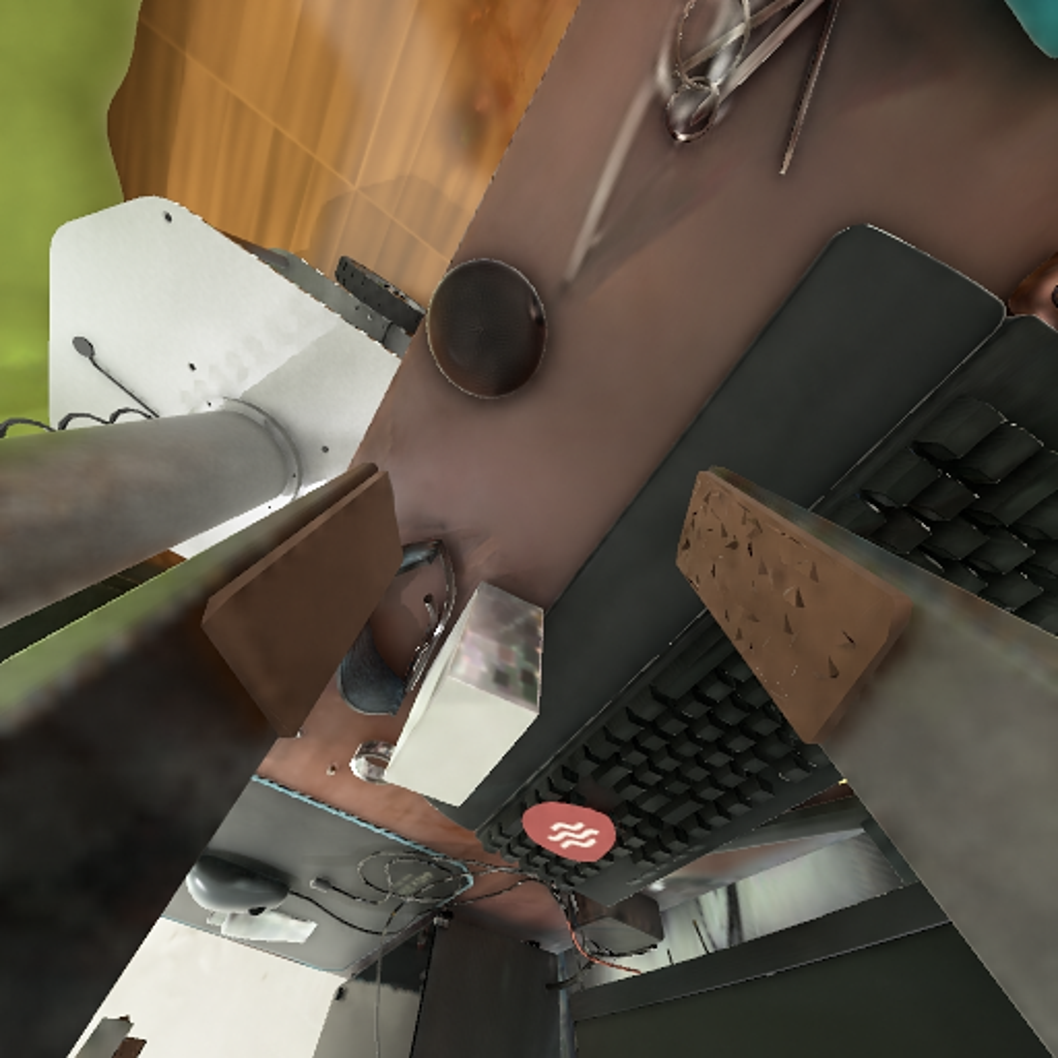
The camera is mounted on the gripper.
Operator: What's the actual width across the dark round knob @ <501, 323> in centimetres?
Robot: Around 5.3 centimeters.
Operator: Which one is less deep in the scene, the shiny ring @ <362, 767> or the white box @ <457, 728>?
Robot: The white box.
